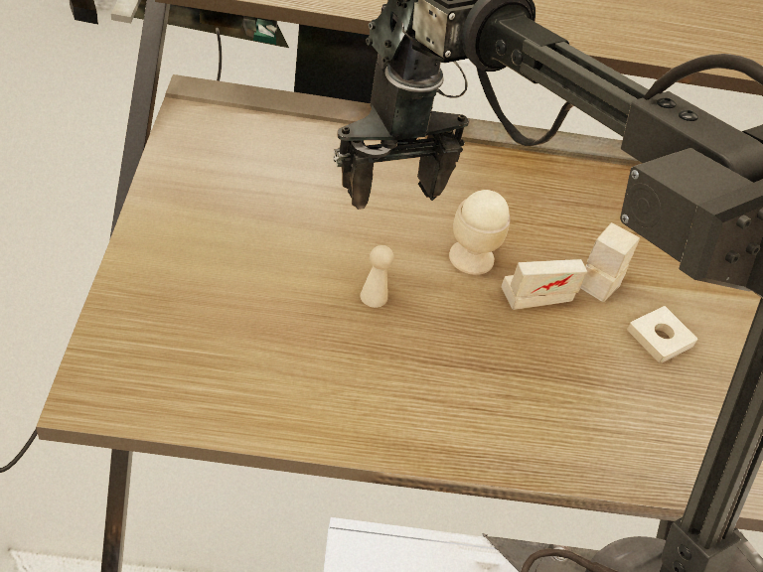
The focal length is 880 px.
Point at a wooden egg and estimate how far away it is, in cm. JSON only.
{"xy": [475, 210], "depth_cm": 76.0}
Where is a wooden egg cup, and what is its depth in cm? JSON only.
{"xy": [466, 258], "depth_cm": 80.4}
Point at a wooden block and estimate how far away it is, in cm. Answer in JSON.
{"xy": [544, 272], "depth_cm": 75.9}
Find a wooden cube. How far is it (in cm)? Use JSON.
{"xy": [610, 255], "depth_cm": 77.5}
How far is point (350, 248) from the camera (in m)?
0.808
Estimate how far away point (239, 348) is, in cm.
71.4
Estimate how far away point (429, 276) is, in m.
0.798
